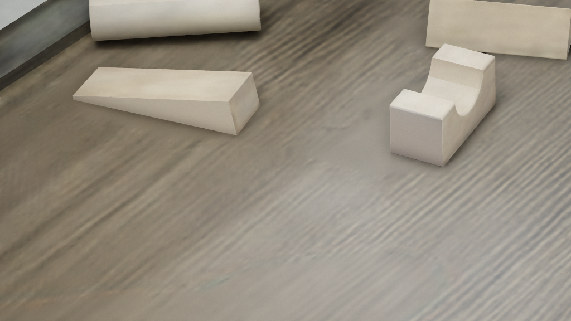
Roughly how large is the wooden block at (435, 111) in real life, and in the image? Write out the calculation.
Real size ≈ 6.9 cm
Endpoints: (400, 155), (484, 53)
Size in the image = √((484 − 400)² + (155 − 53)²) = 132 px
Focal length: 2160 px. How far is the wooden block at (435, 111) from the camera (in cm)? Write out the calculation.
Depth = focal length × real size ÷ size in the image = 2160 × 6.9 ÷ 132 = 112.9 cm
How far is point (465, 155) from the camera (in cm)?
105.8
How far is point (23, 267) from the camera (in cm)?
100.4
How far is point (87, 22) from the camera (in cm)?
117.7
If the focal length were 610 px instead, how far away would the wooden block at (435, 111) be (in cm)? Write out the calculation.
Depth = focal length × real size ÷ size in the image = 610 × 6.9 ÷ 132 = 31.9 cm
